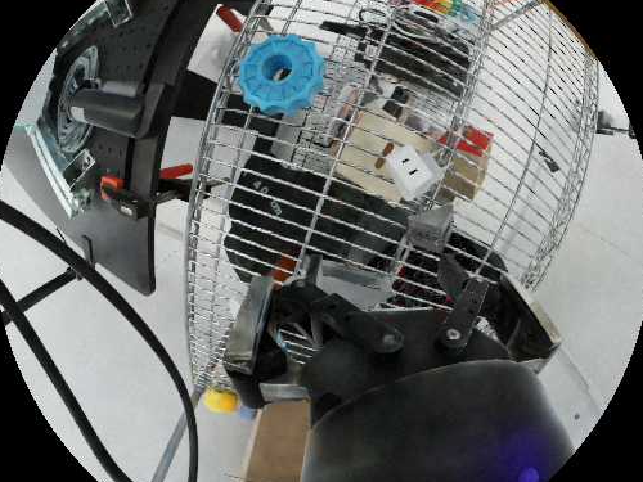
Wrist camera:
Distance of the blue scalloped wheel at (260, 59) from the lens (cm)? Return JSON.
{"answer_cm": 15.1}
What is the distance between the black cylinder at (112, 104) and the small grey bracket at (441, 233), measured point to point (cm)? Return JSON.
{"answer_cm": 34.2}
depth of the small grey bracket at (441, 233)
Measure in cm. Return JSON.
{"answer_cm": 20.2}
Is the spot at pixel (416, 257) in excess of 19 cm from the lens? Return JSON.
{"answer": true}
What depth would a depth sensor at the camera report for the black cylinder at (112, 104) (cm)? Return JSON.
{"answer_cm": 11.7}
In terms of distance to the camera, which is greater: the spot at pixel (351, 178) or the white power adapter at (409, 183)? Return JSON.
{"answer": "spot at pixel (351, 178)"}
